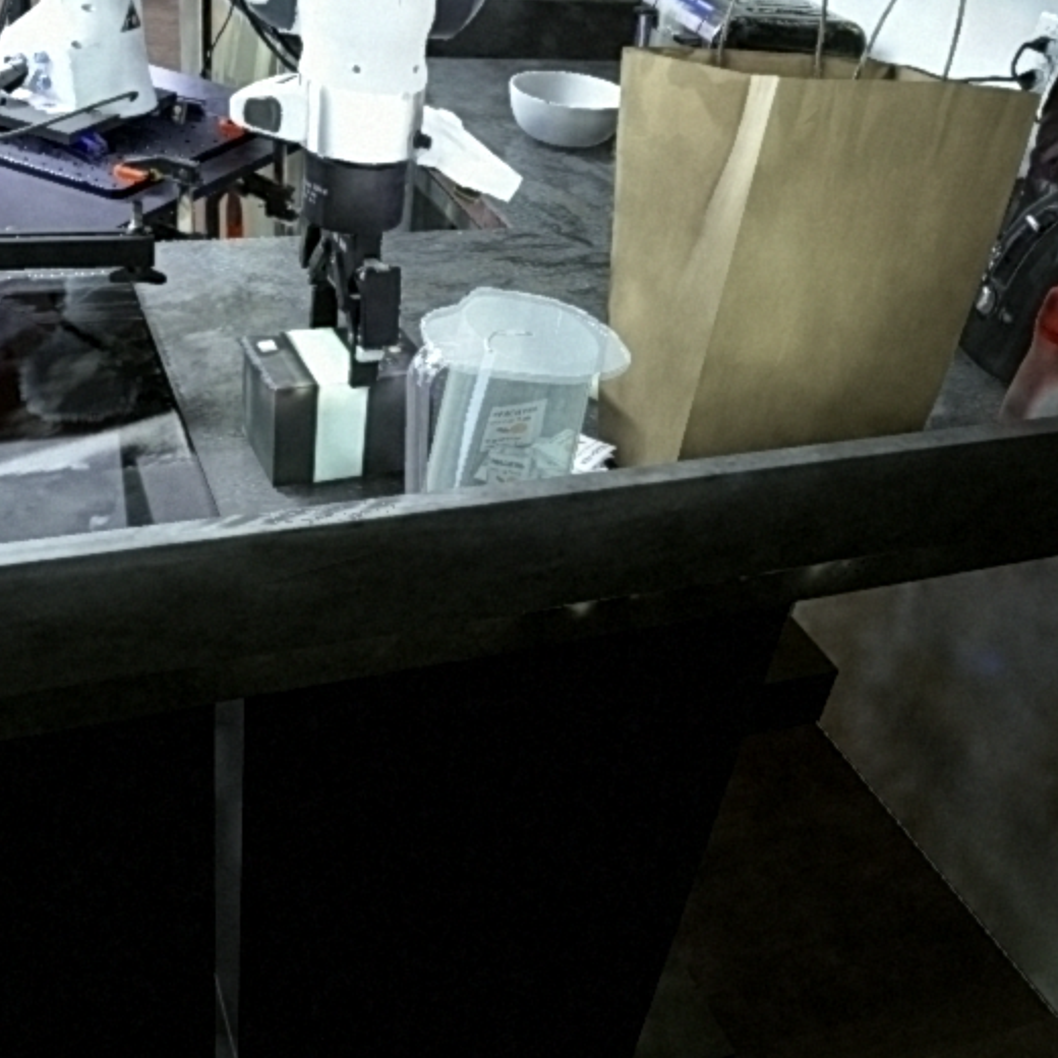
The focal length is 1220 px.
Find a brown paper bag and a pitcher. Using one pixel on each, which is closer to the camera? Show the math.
Brown paper bag: pixel (729, 192), depth ~ 88.9 cm
Pitcher: pixel (489, 348), depth ~ 76.8 cm
Depths: 76.8 < 88.9
Closer: pitcher
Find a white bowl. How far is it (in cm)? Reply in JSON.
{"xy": [578, 119], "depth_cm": 163.6}
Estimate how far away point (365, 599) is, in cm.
78.9
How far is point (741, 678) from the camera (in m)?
0.991
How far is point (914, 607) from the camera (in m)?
1.818
